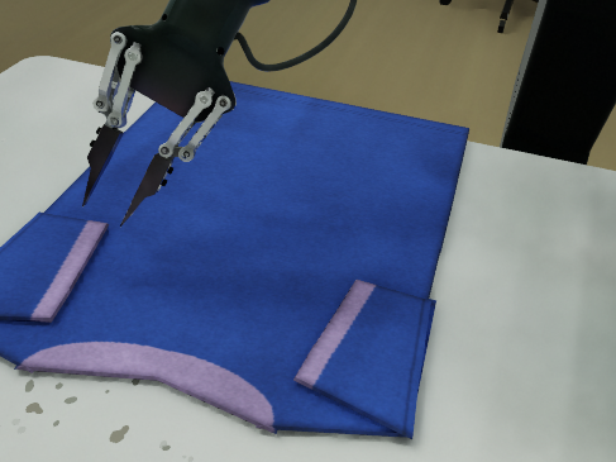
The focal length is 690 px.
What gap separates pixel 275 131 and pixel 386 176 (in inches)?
5.08

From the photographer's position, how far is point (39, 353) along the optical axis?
0.445 m

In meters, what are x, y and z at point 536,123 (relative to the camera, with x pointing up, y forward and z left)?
(0.169, 1.088, -0.364)

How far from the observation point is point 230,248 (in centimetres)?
54.4

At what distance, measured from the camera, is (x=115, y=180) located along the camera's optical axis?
61.1cm

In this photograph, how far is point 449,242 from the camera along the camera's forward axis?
0.576 meters

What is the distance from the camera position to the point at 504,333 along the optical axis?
1.610ft

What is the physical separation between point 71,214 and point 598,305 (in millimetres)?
426

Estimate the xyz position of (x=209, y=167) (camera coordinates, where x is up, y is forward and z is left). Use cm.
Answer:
(5.6, 63.7, 8.9)

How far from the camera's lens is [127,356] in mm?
448

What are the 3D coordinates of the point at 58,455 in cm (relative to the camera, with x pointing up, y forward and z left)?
(-12.8, 39.1, 14.2)

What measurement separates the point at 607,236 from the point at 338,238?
0.244 meters

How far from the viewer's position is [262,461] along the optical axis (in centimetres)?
39.4

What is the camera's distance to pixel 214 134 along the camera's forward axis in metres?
0.686

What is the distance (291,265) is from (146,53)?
18.1 centimetres

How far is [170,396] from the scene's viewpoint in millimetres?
429
